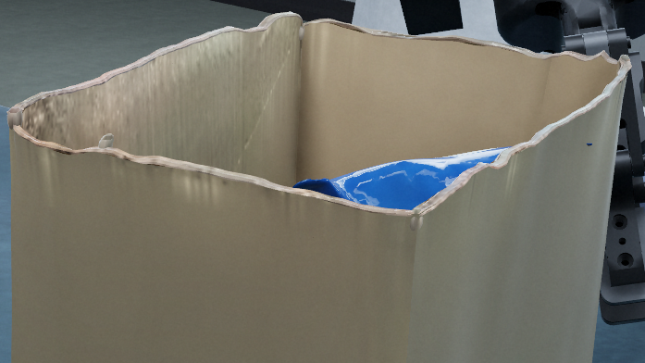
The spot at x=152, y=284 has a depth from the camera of 23.1 inches.
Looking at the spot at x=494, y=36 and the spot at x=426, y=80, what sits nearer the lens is the spot at x=426, y=80.
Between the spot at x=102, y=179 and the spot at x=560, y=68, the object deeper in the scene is the spot at x=560, y=68.
